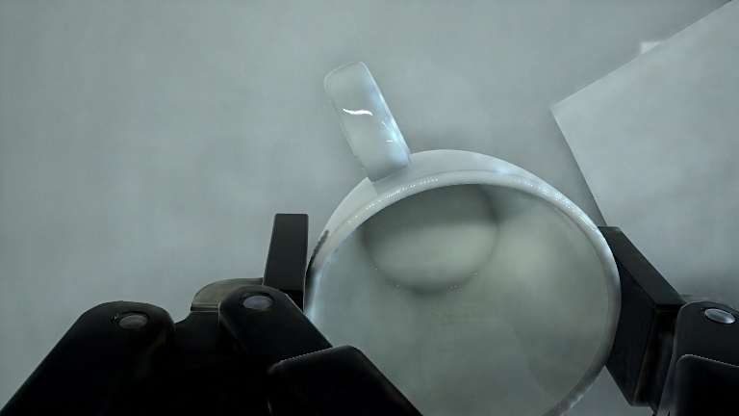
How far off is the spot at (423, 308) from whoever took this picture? 18.9cm or so.
